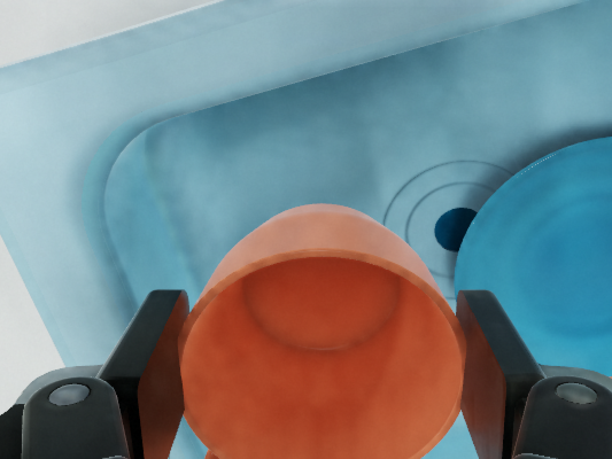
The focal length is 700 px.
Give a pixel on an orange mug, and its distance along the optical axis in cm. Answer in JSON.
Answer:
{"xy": [373, 383], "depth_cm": 16.0}

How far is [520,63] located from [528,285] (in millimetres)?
78

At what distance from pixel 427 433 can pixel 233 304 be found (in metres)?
0.051

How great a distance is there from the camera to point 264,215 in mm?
251

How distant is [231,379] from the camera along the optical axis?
0.153 meters

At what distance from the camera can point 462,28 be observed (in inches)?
6.38

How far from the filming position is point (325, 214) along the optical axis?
13.8cm

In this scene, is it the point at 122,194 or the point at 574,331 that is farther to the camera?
the point at 574,331

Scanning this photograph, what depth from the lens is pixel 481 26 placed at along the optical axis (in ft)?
0.533

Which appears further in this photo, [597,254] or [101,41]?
[597,254]

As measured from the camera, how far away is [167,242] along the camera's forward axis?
0.779 ft

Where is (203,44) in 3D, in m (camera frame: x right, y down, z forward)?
(-0.024, -0.044, 0.165)

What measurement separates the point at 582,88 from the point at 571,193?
3.4cm

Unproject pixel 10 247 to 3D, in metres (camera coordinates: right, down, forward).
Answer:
(-0.080, 0.005, 0.192)

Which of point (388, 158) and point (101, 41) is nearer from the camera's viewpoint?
point (101, 41)

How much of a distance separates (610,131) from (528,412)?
0.565 feet

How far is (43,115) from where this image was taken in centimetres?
17.4

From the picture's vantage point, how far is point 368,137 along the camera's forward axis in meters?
0.237
